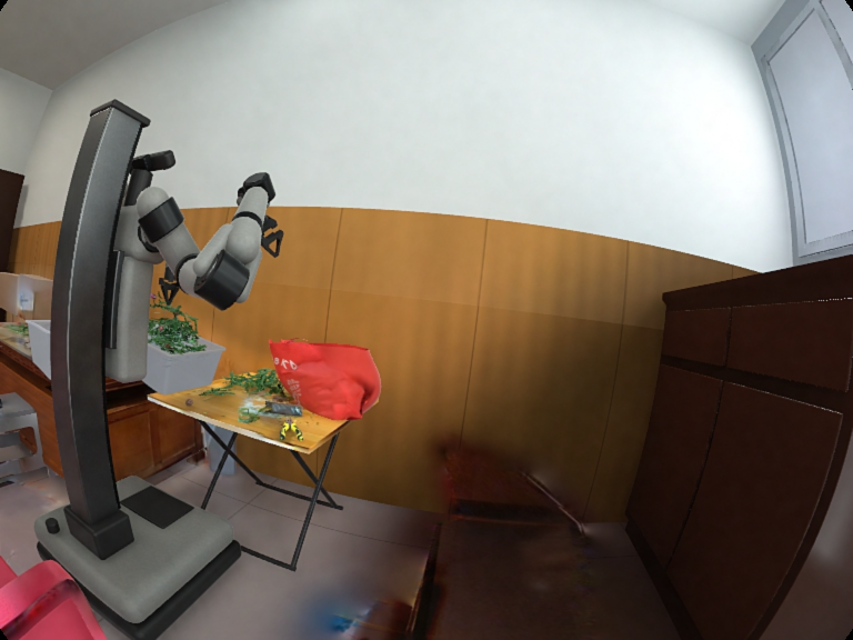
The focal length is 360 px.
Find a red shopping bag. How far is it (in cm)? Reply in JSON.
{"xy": [324, 369], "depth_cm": 110.3}
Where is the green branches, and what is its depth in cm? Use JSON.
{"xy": [167, 338], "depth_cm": 93.5}
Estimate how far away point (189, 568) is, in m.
0.61
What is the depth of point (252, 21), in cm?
152.2
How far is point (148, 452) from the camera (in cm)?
107.3
